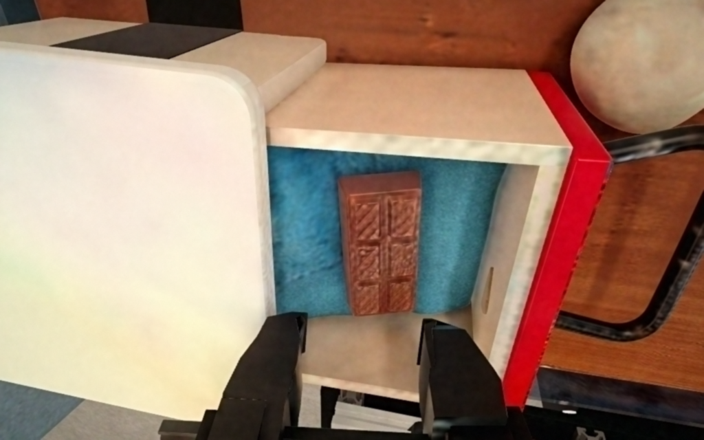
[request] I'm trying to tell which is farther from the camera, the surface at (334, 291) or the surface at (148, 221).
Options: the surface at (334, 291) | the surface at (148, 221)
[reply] the surface at (334, 291)
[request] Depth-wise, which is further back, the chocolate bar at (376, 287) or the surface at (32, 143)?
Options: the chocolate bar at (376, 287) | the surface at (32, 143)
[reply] the chocolate bar at (376, 287)
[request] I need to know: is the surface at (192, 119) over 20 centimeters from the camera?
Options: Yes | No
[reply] No
